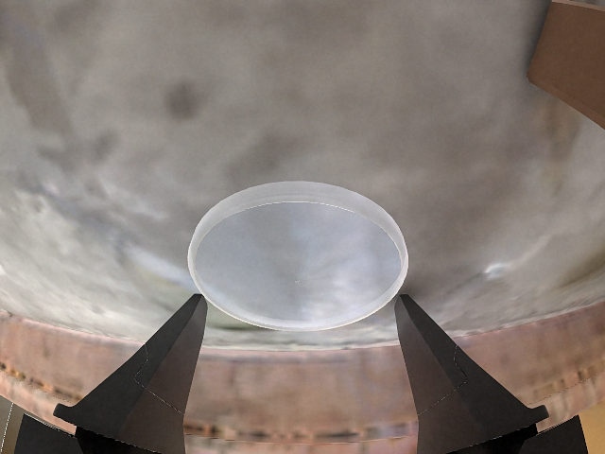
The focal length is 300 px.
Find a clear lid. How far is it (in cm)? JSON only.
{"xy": [280, 236], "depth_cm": 9.1}
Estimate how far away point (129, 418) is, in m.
0.063
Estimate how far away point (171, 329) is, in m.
0.098
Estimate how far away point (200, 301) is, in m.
0.119
